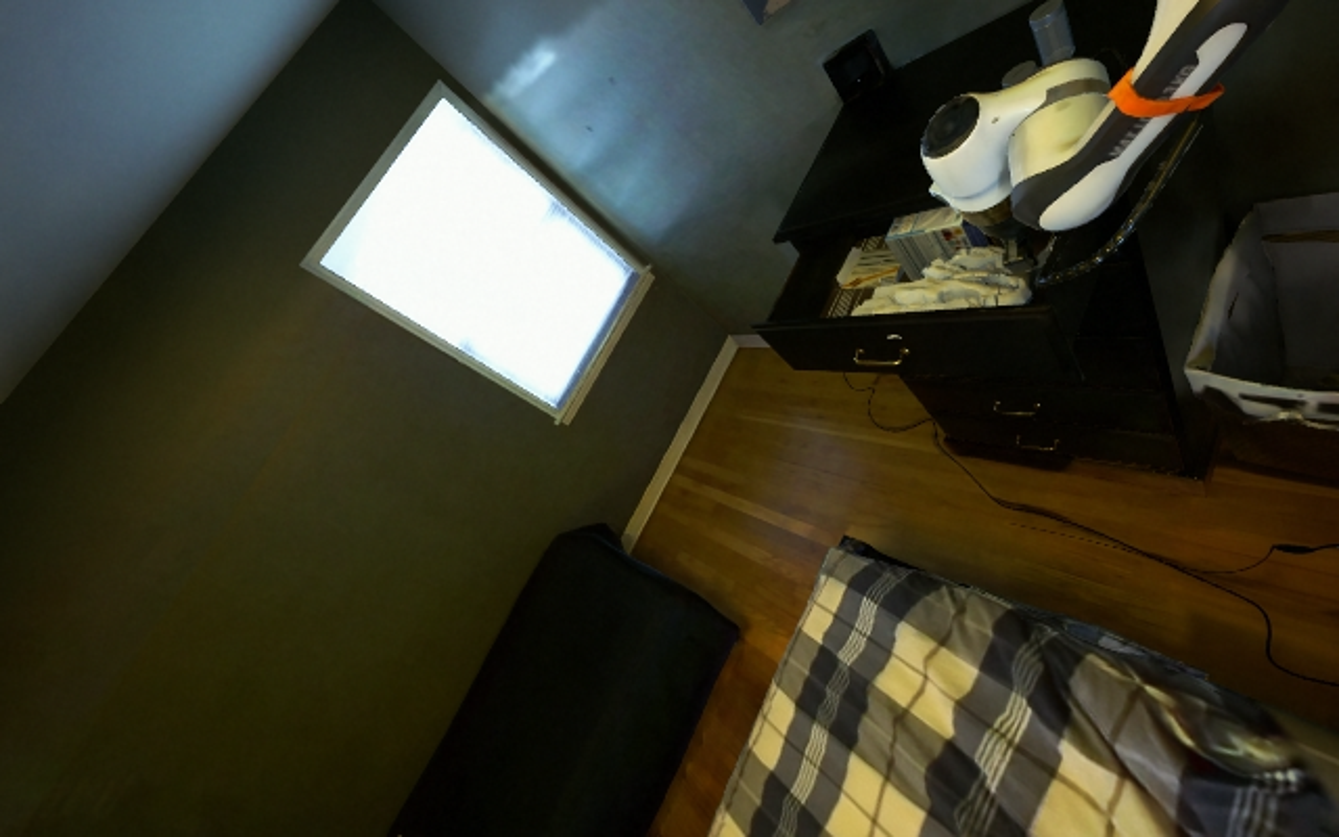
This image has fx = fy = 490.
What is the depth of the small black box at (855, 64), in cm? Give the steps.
Real span ≈ 12.4 cm
Opposite edges: (845, 44), (869, 91)
Span in the image = √((869 − 845)² + (91 − 44)²) = 53 px
Depth = focal length × real span / span in the image = 490 × 12.4 / 53 = 114.6 cm
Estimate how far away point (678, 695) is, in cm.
183.3
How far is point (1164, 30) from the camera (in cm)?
38.7
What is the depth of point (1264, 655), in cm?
111.0
